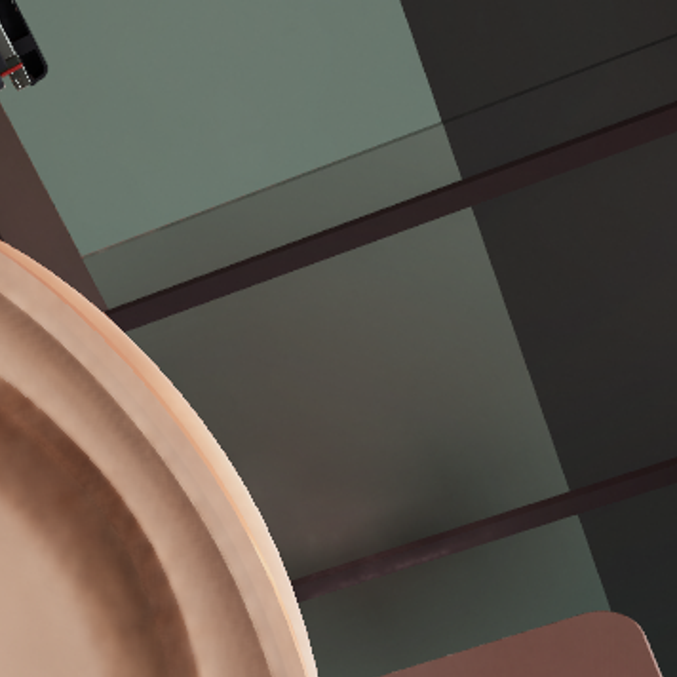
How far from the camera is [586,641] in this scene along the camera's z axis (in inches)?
34.40

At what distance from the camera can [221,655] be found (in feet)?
0.327

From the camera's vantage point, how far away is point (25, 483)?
0.106m

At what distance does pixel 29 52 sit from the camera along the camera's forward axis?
0.517 metres

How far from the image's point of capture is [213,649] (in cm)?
10.0

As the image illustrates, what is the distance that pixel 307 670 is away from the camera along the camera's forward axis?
92 mm

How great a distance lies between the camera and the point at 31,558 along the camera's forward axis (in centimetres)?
10.6

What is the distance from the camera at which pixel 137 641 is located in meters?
0.108
